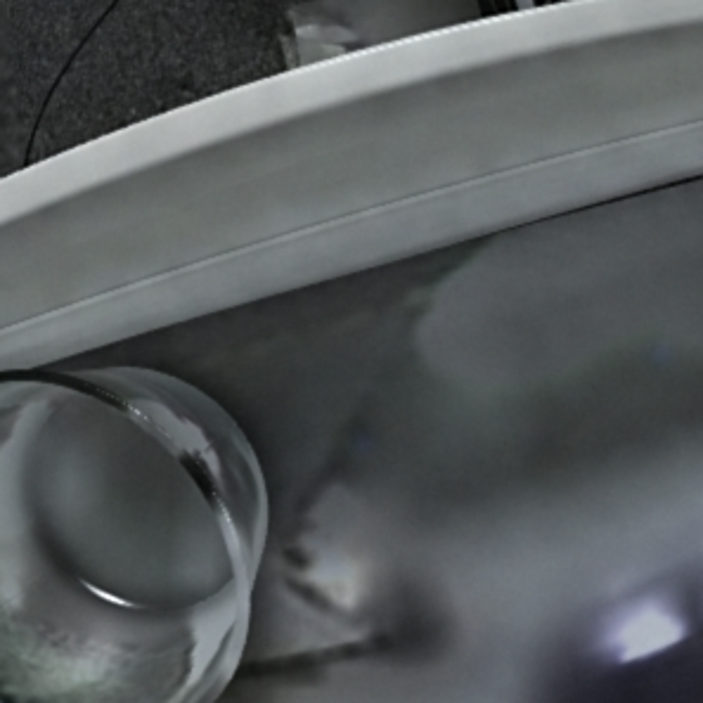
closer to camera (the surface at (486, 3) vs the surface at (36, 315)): The surface at (36, 315)
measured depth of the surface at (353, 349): 21 centimeters
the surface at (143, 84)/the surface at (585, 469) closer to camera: The surface at (585, 469)
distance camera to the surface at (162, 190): 8 centimeters
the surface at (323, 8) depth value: 87 centimeters
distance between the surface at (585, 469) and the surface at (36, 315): 19 centimeters
